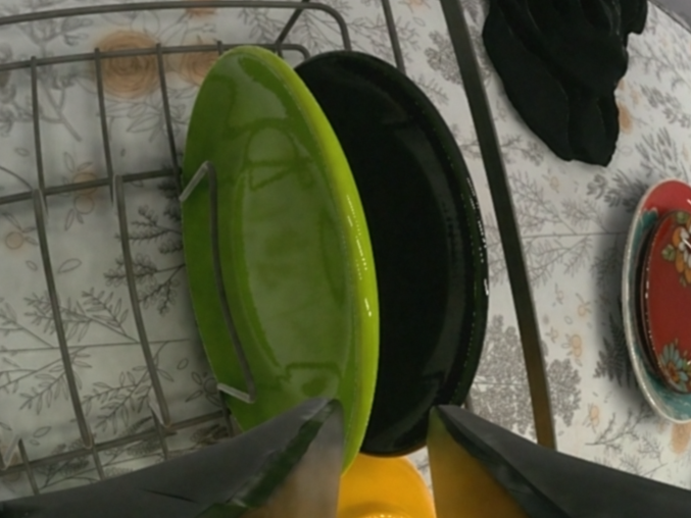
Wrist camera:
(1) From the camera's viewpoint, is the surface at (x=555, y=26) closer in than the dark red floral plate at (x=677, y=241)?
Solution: Yes.
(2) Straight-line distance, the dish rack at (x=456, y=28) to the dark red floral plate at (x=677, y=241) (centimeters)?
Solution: 34.4 centimeters.
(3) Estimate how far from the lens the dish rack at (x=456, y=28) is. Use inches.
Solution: 7.7 inches.
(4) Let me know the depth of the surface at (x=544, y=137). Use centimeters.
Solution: 36.5 centimeters.
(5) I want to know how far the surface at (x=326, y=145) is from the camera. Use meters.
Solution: 0.121 meters.
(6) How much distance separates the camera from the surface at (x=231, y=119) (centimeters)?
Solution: 19.8 centimeters.
